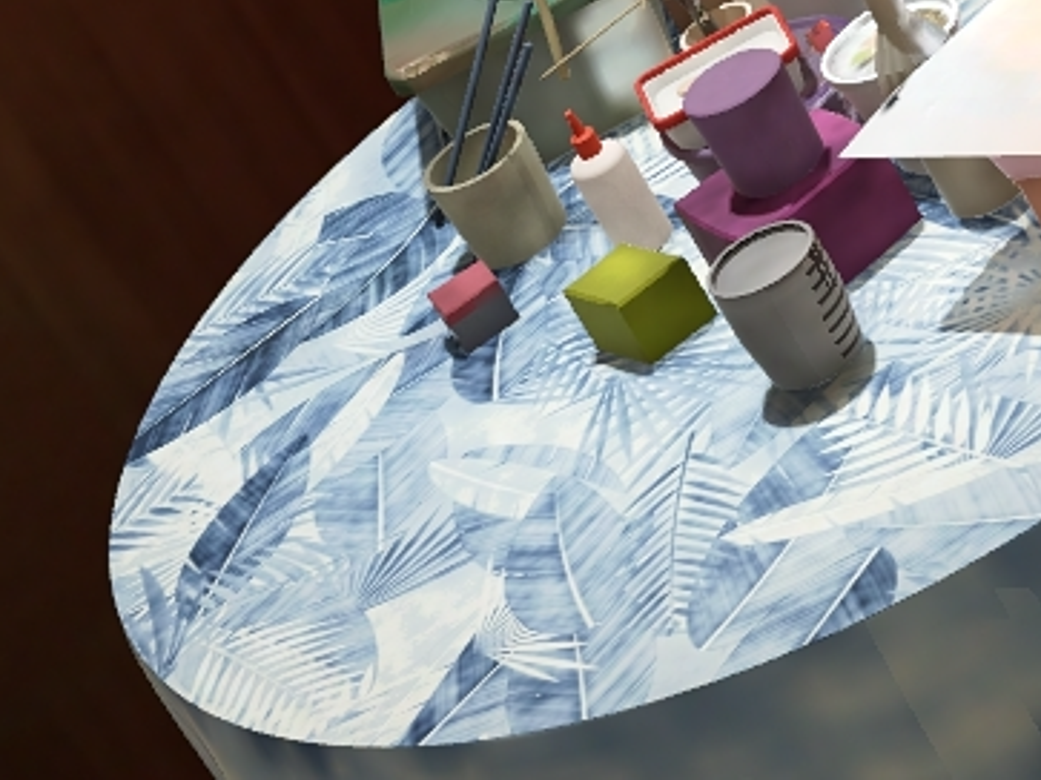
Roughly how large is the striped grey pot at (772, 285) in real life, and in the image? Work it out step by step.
Physical size ~ 12.4 cm
Opposite edges: (746, 235), (829, 377)
Size in the image = sqrt((829 - 746)**2 + (377 - 235)**2) = 164 px
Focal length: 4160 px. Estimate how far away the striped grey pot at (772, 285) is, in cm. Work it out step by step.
Depth = focal length * physical size / size in the image = 4160 * 12.4 / 164 = 314.5 cm
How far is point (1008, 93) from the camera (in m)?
2.961
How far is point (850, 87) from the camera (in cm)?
317.2
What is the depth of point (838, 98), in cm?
325.4
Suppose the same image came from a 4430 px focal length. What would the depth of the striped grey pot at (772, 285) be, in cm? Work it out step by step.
Depth = focal length * physical size / size in the image = 4430 * 12.4 / 164 = 335.0 cm
